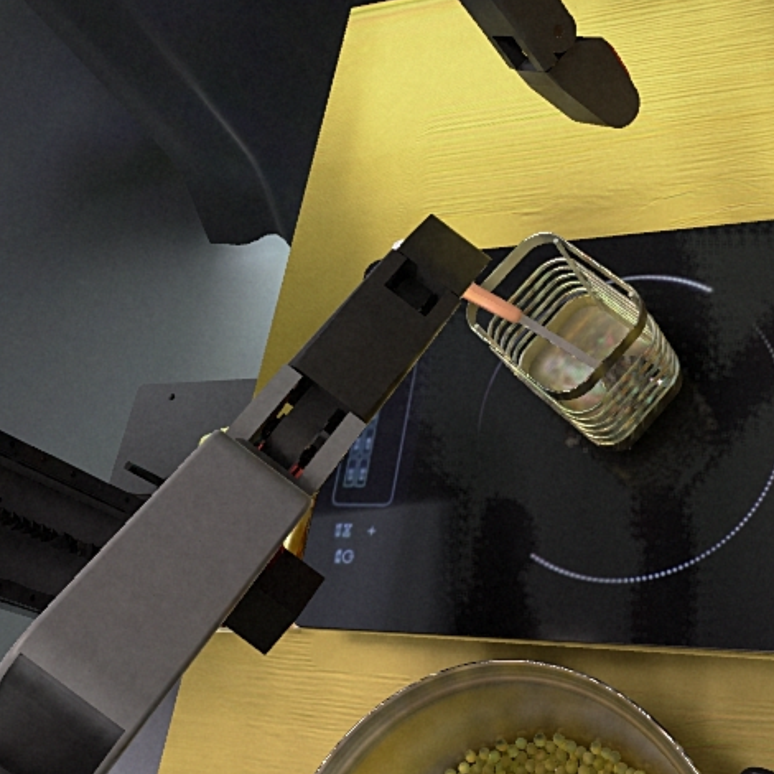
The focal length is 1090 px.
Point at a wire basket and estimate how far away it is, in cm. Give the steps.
Location: (620, 326)
Opposite edges: (499, 266), (663, 409)
Size in the image = sqrt((663 - 499)**2 + (409 - 266)**2) = 218 px
Physical size ~ 13.3 cm
Distance = focal length * physical size / size in the image = 1090 * 13.3 / 218 = 66.5 cm
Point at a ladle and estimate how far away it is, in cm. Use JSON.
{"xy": [475, 297], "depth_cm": 64.2}
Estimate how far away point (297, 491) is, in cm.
39.9
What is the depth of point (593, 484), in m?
0.68
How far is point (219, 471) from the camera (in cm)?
38.7
